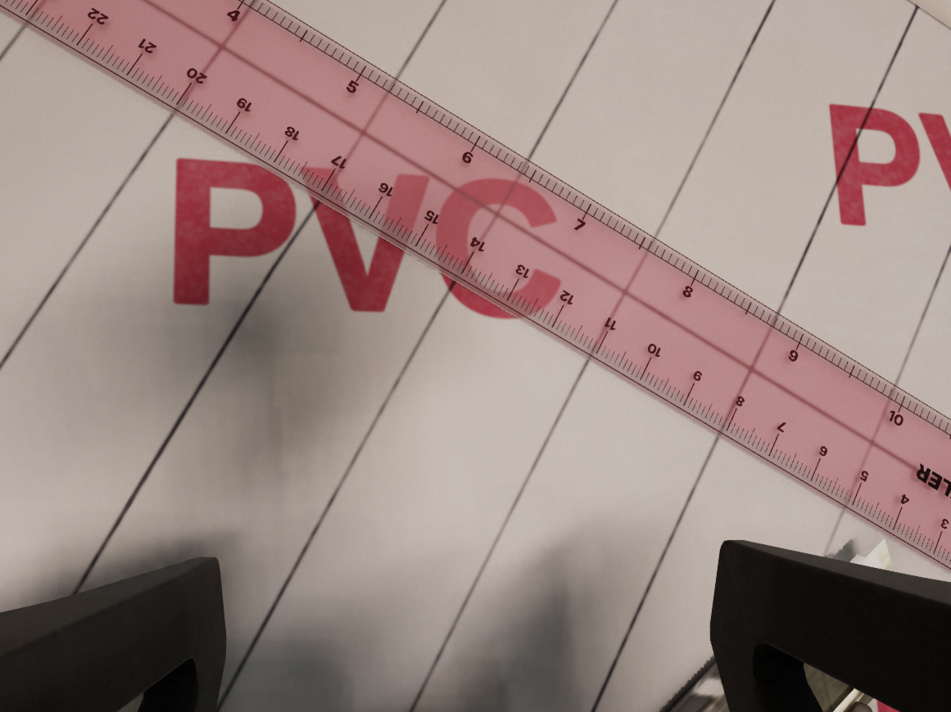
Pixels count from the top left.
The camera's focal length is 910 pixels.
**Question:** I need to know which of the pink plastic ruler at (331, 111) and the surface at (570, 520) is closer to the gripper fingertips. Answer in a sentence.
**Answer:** The surface at (570, 520) — that one's closer.

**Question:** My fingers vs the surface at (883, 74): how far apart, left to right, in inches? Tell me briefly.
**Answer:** Best guess: 3.8 inches to the right.

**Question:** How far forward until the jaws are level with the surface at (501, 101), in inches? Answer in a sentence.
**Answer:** I'd say 3.7 inches.

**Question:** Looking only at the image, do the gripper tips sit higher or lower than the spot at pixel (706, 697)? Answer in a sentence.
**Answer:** In the image, the gripper tips appear higher than the spot at pixel (706, 697).

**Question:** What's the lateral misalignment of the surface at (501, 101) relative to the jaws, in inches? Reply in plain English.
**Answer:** 0.4 inches to the right to line up with the surface at (501, 101).

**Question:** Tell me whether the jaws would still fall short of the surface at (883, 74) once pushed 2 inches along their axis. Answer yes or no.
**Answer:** yes

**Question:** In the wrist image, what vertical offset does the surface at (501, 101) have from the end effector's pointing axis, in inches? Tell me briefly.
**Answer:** Target offset 2.3 inches up.

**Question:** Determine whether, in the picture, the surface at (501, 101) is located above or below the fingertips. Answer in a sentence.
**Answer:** The surface at (501, 101) appears above the fingertips in the picture.

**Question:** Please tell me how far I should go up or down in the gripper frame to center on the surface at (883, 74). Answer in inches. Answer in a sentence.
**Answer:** The up/down move of the end effector in its own frame that lines it up with the surface at (883, 74) is 2.5 inches up.

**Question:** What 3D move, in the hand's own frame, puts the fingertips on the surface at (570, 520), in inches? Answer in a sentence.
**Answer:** The fingertips will meet the surface at (570, 520) after a gripper-frame move of 0.9 inches to the right, 0.6 inches down and 2.1 inches forward.

